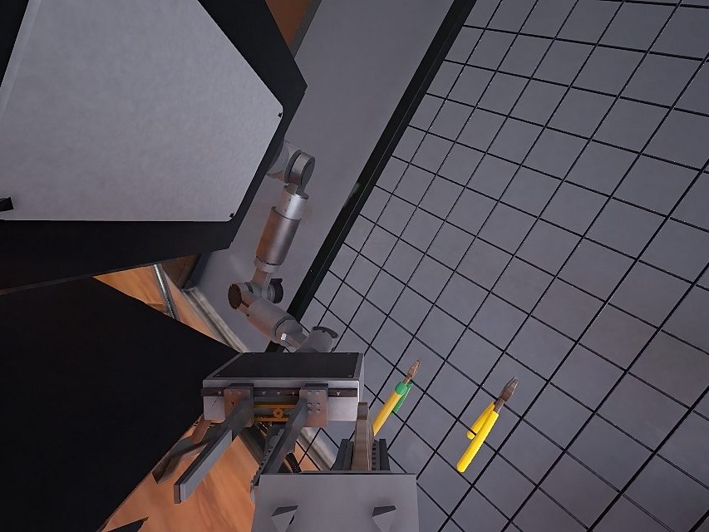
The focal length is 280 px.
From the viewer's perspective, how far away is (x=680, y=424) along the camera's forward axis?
0.314 metres

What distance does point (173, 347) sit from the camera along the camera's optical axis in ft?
1.503

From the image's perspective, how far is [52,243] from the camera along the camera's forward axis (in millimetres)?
170

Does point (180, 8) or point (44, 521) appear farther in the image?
point (44, 521)

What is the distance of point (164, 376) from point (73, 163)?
1.131ft

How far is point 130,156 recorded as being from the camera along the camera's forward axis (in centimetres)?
17.9

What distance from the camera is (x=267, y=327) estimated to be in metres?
0.545

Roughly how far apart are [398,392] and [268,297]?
385 millimetres

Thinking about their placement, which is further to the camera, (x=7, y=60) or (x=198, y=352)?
(x=198, y=352)

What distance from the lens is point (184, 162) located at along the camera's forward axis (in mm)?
222

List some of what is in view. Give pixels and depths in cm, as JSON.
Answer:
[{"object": "black wire grid rack", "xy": [459, 6], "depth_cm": 50.4}, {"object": "yellow handled cutters", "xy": [469, 455], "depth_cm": 39.1}]

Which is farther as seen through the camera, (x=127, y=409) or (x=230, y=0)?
(x=127, y=409)

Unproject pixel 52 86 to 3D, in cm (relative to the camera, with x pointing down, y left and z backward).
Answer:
(-7.6, 12.8, -12.9)

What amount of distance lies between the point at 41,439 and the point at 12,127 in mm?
307

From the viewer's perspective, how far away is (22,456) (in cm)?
26.4

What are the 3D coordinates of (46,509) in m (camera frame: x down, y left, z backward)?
(0.195, 0.244, -0.241)

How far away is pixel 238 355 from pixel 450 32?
660 mm

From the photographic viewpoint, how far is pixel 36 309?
0.408 metres
